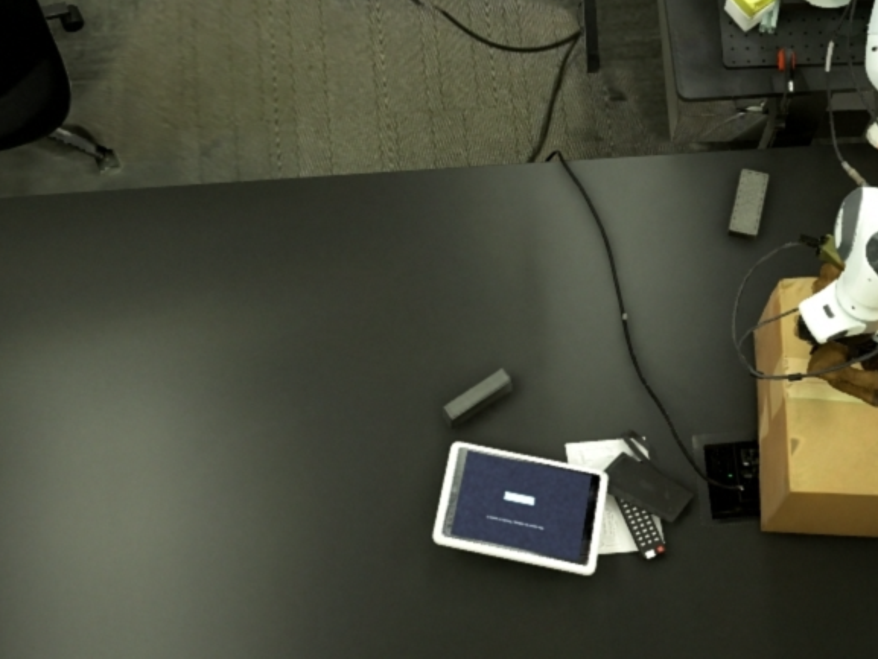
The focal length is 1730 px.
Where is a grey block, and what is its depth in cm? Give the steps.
Position in the image: (749, 204)
Opposite edges: (741, 238), (755, 172)
Size in pixels = √((755 - 741)² + (238 - 172)²) = 67 px
Actual size ≈ 12.9 cm
Depth = focal length · actual size / size in pixels = 1730 · 12.9 / 67 = 333.1 cm
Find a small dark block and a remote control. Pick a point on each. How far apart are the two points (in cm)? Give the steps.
Small dark block: pixel (467, 407), depth ≈ 297.4 cm
Remote control: pixel (648, 531), depth ≈ 291.4 cm
Gap in the image plane ≈ 36.2 cm
Depth gap = 297.4 - 291.4 = 6.0 cm
Straight-line distance = √(gap in the image plane² + depth gap²) = √(36.2² + 6.0²) = 36.7 cm
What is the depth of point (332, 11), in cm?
418.7
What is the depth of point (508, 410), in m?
3.03
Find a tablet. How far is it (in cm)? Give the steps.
Position in the image: (480, 495)
Opposite edges: (441, 491), (600, 524)
Size in pixels = √((600 - 441)² + (524 - 491)²) = 162 px
Actual size ≈ 27.0 cm
Depth = focal length · actual size / size in pixels = 1730 · 27.0 / 162 = 288.3 cm
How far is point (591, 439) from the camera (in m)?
3.00
